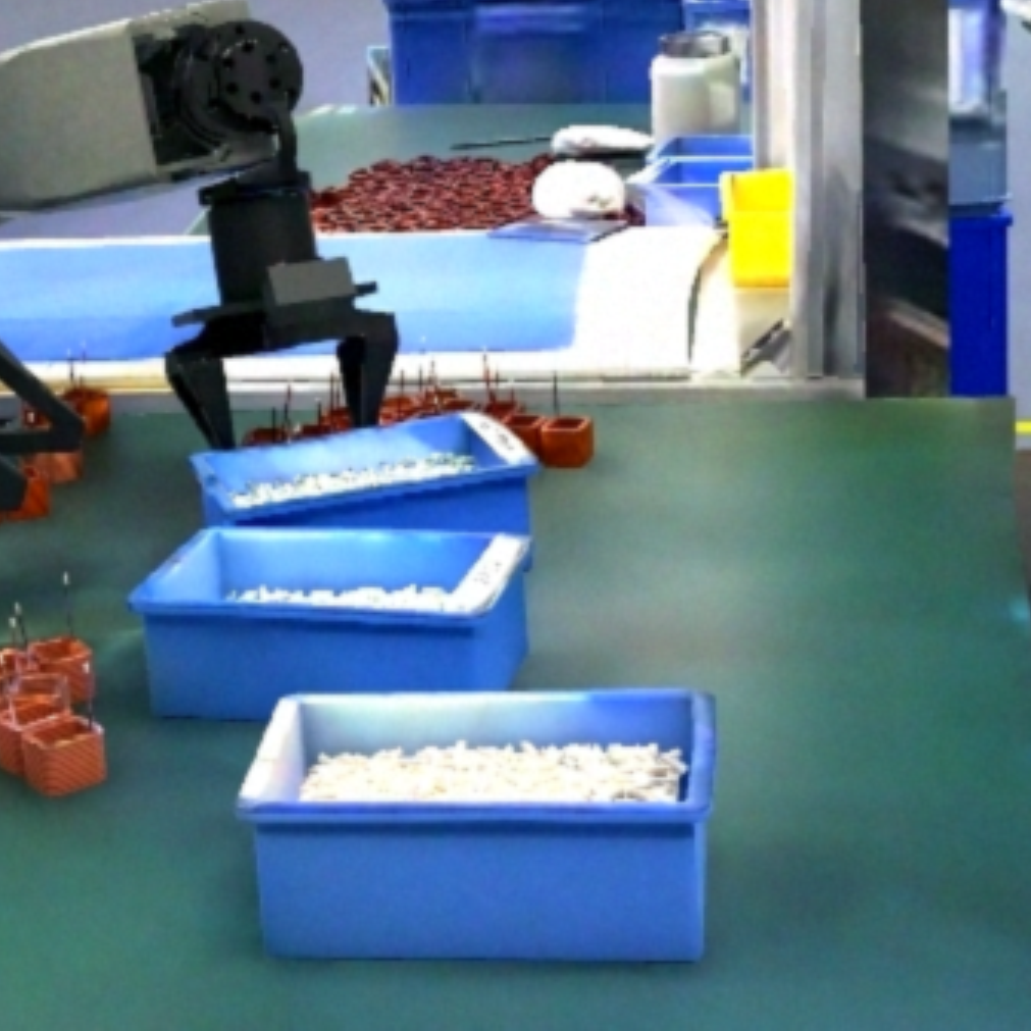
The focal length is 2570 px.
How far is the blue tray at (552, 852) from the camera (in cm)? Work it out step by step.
Real size ≈ 15.9 cm
Edge pixels: (253, 826), (705, 826)
Size in pixels = 705 - 253 = 452 px
Depth = focal length × real size / size in pixels = 2570 × 15.9 / 452 = 90.4 cm
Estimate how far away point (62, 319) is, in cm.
186.0
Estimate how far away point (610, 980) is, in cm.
89.7
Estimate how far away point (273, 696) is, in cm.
113.4
